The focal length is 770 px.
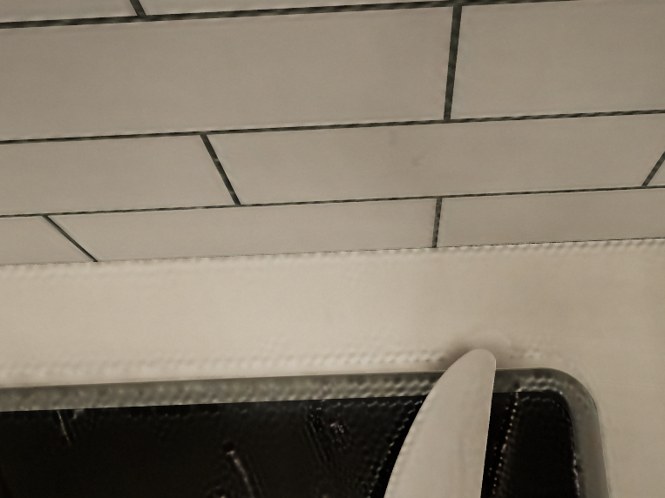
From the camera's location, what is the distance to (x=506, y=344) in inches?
8.31

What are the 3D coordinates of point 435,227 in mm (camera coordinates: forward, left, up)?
(208, -28, 6)

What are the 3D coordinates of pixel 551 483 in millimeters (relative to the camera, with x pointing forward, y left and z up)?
(194, -56, -60)

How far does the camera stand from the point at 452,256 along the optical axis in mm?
221

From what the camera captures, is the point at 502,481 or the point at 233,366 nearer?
the point at 502,481

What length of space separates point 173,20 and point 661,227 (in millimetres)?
148

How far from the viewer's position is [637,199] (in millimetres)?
192

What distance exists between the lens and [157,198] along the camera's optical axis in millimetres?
189

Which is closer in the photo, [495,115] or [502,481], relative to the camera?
[495,115]

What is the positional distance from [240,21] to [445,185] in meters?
0.075

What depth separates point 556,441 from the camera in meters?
0.197

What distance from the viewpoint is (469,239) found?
0.217 metres

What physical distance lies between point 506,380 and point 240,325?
0.075 meters

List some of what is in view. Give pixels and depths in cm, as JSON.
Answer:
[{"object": "knife", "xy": [445, 426], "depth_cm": 19.7}]

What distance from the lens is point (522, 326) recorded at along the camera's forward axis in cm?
21.2

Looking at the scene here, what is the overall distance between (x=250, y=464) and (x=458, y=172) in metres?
0.093

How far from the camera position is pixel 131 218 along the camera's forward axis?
0.200 m

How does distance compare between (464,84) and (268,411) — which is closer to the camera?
(464,84)
